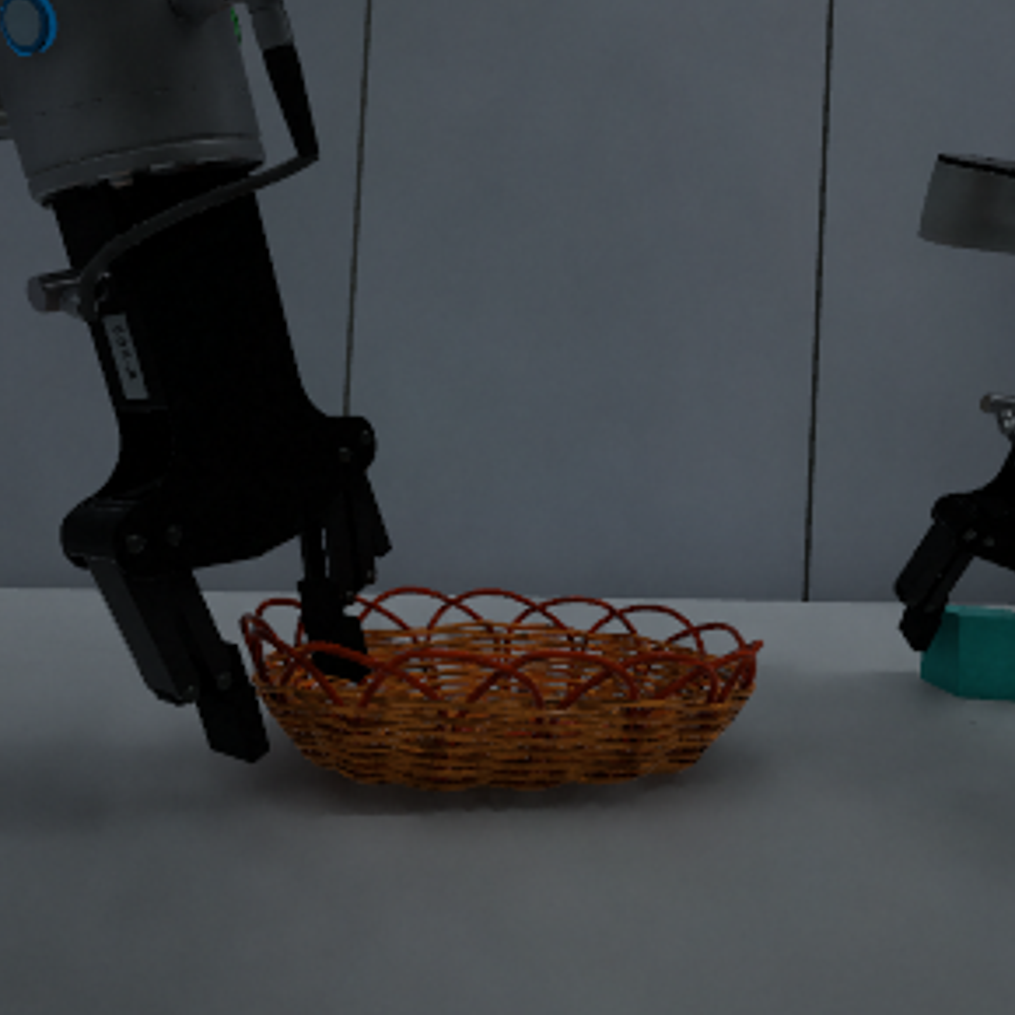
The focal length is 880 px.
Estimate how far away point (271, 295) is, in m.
0.233
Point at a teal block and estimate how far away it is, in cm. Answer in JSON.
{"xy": [967, 656], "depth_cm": 42.0}
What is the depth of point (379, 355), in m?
0.688
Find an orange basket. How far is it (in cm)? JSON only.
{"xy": [362, 715], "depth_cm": 24.1}
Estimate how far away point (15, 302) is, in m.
0.622
